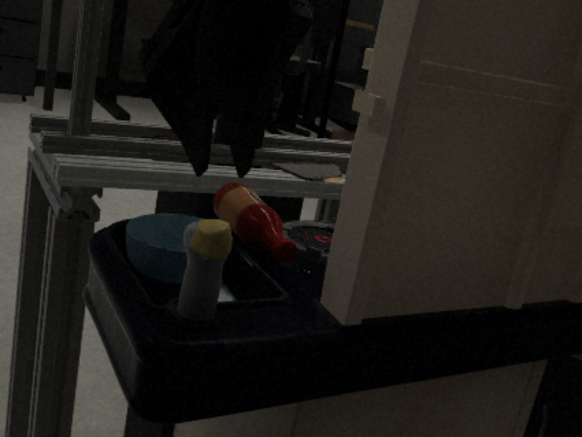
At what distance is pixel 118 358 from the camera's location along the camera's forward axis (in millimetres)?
360

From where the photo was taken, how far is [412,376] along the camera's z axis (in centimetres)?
40.6

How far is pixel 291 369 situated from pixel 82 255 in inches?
13.74

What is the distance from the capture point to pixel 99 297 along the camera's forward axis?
40.2 cm

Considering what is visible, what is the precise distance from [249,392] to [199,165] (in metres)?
0.159

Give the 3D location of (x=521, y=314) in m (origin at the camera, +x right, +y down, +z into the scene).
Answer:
(0.163, 0.068, 0.443)

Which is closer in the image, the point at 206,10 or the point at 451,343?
the point at 206,10

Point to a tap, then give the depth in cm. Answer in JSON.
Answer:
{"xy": [203, 291], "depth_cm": 33.1}

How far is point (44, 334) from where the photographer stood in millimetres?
646

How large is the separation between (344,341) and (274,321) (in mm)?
42

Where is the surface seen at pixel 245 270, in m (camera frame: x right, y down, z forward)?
(-0.030, 0.035, 0.434)

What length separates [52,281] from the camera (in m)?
0.629

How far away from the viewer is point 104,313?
15.34 inches

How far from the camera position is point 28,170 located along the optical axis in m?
0.765

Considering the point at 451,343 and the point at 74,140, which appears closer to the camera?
the point at 451,343

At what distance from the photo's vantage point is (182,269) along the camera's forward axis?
16.34 inches

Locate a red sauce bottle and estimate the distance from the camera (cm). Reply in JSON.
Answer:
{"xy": [244, 208], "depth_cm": 45.8}

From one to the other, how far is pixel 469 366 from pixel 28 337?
593mm

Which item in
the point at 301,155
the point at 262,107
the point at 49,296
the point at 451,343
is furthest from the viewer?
the point at 301,155
